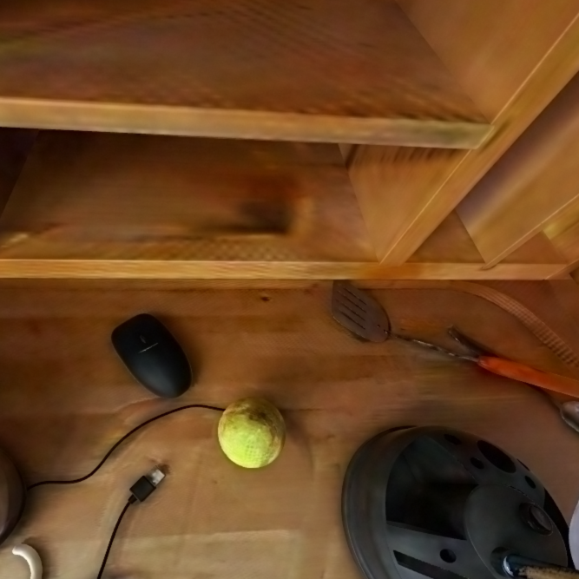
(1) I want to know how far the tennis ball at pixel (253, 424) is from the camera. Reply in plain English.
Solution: The estimated depth of the tennis ball at pixel (253, 424) from the camera is 20.9 cm.
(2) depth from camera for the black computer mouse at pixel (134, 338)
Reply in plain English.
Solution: The picture puts the black computer mouse at pixel (134, 338) at a depth of 26.0 cm.
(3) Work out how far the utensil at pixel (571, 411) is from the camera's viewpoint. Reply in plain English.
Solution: The camera sees the utensil at pixel (571, 411) at a depth of 38.1 cm.
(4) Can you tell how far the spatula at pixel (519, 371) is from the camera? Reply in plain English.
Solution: From the lens, the spatula at pixel (519, 371) is about 37.5 cm away.
